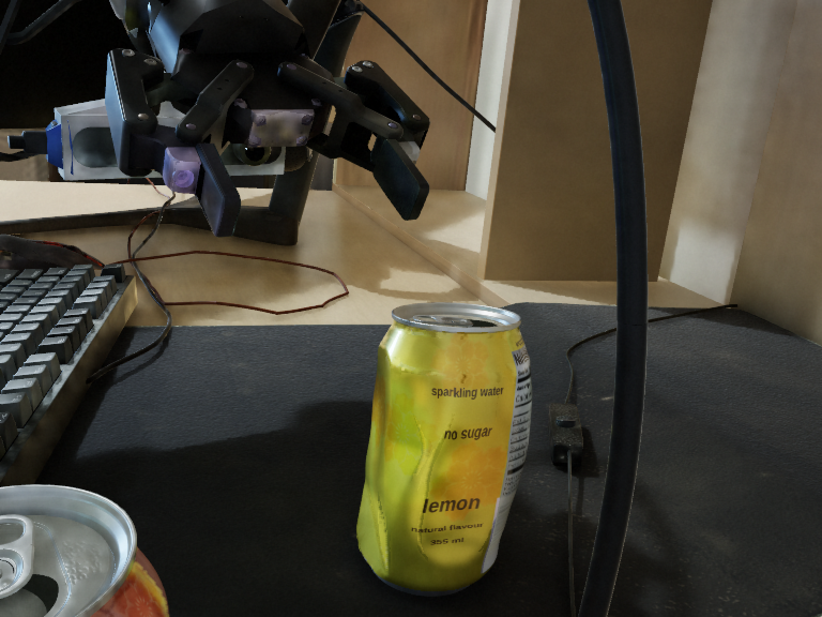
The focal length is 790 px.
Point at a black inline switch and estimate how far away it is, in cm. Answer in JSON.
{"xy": [566, 425], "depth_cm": 47.2}
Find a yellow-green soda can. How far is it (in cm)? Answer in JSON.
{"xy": [478, 448], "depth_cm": 30.9}
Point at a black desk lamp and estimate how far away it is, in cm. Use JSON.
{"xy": [600, 585], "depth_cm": 18.9}
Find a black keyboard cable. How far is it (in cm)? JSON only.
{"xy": [165, 310], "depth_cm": 66.4}
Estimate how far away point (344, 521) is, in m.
0.386
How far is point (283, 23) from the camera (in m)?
0.395
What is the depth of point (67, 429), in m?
0.450
